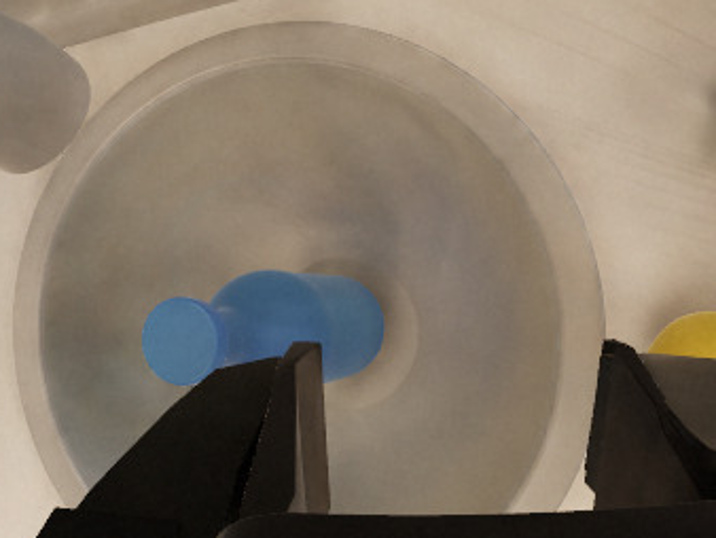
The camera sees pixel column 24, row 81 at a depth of 9.6 centimetres.
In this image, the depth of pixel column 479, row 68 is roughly 18.5 centimetres.
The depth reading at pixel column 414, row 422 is 23.9 centimetres.
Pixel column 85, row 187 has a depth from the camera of 21.4 centimetres.
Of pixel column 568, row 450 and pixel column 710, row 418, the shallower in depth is pixel column 710, row 418.
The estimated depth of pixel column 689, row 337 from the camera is 14.5 centimetres.
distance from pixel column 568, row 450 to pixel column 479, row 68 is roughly 9.2 centimetres
